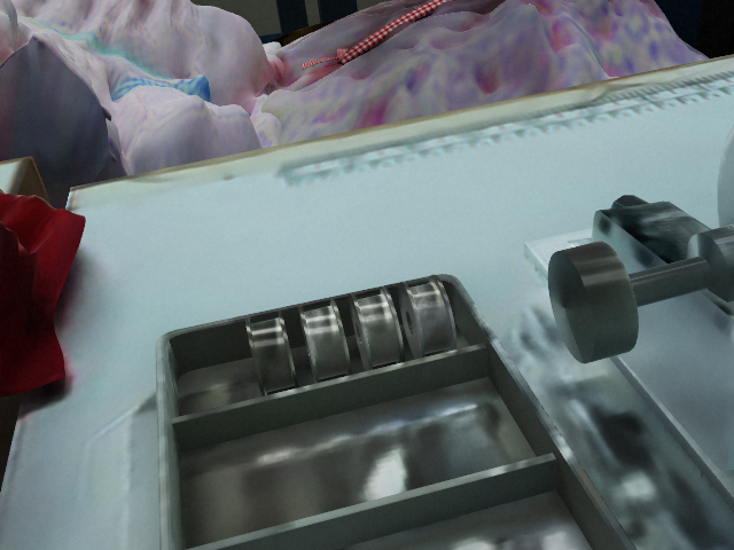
Between the point at (565,331) and the bobbin at (318,321), which is further from where the shot was taken?
A) the bobbin at (318,321)
B) the point at (565,331)
A
depth check: the red checked strap at (368,41) beyond the point at (258,372)?
A) No
B) Yes
B
Find the distance between the point at (460,321) and the camera.
A) 19.6cm
B) 1.9cm
C) 9.0cm
D) 4.2cm
A
Would you say the point at (400,464) is behind the point at (124,112), depth-wise, from the camera's view?
A) Yes
B) No
B
Along the viewing direction, how far away is the point at (721,280)?
A) 22.7cm
B) 36.5cm
C) 14.1cm
D) 58.8cm
C
